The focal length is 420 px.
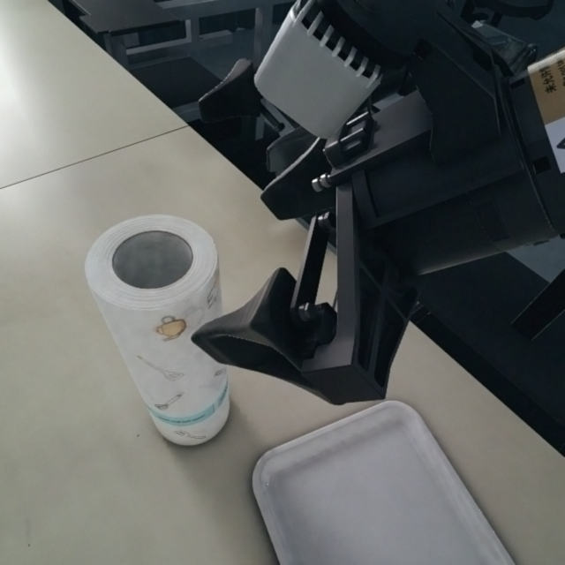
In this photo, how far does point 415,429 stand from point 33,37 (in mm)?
1119

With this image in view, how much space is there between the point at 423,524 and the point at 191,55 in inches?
71.73

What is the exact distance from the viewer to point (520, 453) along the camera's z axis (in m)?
0.46

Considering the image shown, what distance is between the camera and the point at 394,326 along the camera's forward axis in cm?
15.2

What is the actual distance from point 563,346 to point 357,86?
55.5cm

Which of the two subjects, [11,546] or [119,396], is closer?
[11,546]

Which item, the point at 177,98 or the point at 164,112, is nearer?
the point at 164,112

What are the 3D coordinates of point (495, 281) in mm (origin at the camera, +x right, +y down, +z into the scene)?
(294, -2, 577)

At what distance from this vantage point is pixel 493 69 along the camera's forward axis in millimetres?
131

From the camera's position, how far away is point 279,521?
0.39m

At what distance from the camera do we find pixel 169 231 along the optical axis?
0.28 meters

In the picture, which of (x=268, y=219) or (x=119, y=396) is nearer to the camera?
(x=119, y=396)

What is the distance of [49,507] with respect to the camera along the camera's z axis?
381 mm

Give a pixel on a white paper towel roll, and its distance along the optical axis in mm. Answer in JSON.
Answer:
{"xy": [162, 294], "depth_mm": 242}

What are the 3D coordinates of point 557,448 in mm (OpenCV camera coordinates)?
(527, 319, 803)

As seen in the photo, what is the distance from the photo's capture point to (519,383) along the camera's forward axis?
48.3 centimetres

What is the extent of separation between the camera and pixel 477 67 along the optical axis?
0.12m

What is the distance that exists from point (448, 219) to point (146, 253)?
0.687 feet
